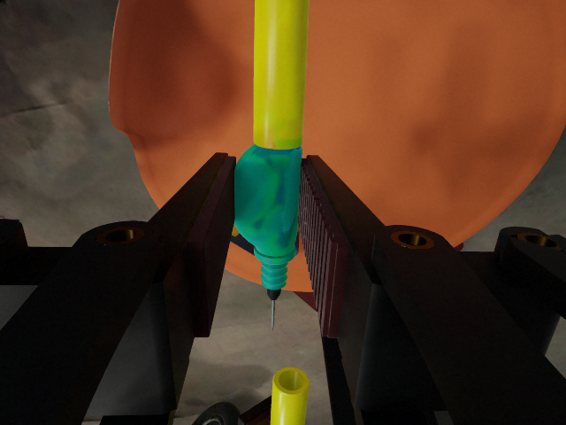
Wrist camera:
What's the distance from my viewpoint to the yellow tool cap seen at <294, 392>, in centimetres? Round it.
15 cm

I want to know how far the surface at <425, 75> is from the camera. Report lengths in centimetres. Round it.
21 cm

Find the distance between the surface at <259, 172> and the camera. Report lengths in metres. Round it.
0.11 m

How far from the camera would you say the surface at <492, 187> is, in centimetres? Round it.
27 cm

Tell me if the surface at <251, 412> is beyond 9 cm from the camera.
yes

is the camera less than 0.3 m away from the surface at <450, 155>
yes

